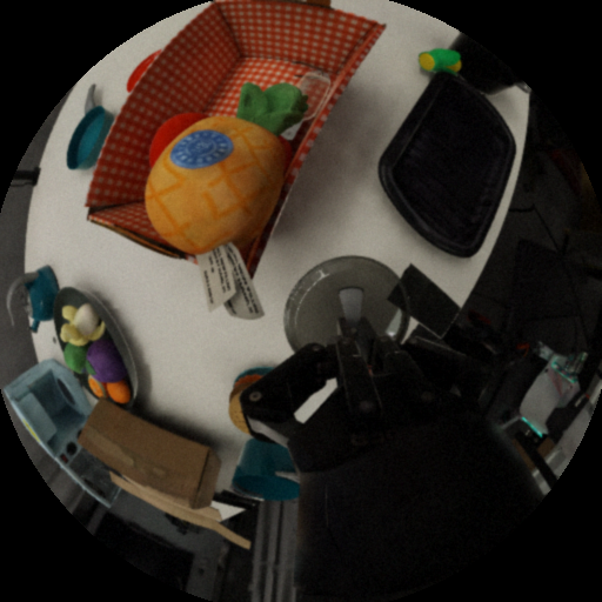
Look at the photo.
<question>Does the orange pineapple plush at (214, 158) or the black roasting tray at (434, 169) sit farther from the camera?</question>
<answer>black roasting tray</answer>
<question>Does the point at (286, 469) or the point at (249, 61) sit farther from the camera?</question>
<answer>point at (286, 469)</answer>
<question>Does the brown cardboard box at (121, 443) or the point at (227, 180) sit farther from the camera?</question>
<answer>brown cardboard box at (121, 443)</answer>
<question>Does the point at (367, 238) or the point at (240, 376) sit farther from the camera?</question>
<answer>point at (240, 376)</answer>
